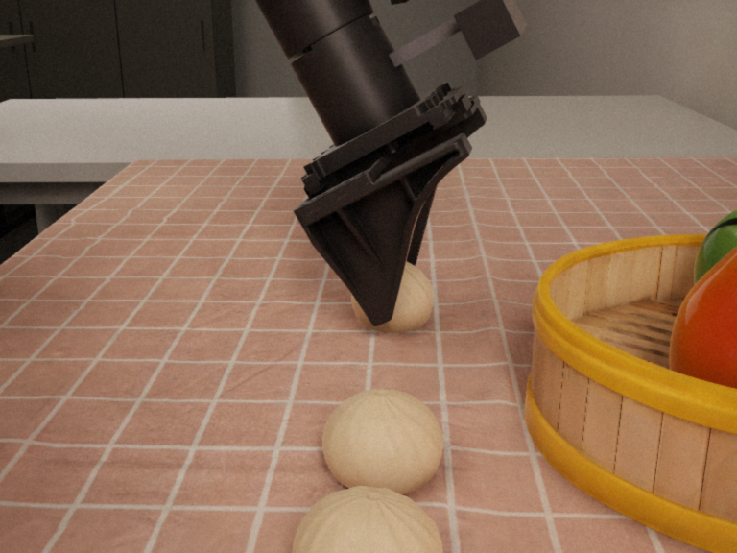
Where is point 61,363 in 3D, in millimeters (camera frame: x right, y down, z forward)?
(-174, 49, 497)

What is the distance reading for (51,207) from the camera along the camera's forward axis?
1.59 meters

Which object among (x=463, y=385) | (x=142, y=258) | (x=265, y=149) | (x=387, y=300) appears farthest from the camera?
(x=265, y=149)

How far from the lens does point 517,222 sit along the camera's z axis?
2.532ft

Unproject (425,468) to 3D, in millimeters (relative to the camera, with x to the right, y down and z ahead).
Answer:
(24, 80, 364)

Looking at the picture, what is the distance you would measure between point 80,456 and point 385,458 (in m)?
0.15

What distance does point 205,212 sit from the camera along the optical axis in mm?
807

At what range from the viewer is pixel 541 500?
36.6 cm

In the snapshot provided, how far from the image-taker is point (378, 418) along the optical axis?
363 mm

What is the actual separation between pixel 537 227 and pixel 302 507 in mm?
453

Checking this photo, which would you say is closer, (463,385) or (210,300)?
(463,385)

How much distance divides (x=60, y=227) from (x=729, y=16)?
1.02 metres

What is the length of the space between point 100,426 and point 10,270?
276 millimetres

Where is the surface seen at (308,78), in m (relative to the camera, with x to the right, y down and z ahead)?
(-0.034, -0.111, 0.490)

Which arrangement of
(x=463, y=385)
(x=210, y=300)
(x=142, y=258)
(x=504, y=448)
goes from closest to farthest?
(x=504, y=448) → (x=463, y=385) → (x=210, y=300) → (x=142, y=258)

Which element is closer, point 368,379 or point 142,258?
point 368,379

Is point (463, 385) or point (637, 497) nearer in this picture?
point (637, 497)

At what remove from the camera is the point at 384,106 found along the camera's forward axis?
1.589ft

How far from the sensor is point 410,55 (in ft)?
1.60

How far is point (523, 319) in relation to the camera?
21.82 inches

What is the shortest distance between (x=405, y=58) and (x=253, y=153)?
649mm

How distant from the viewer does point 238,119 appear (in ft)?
4.49

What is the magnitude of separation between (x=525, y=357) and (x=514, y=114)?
95.4cm
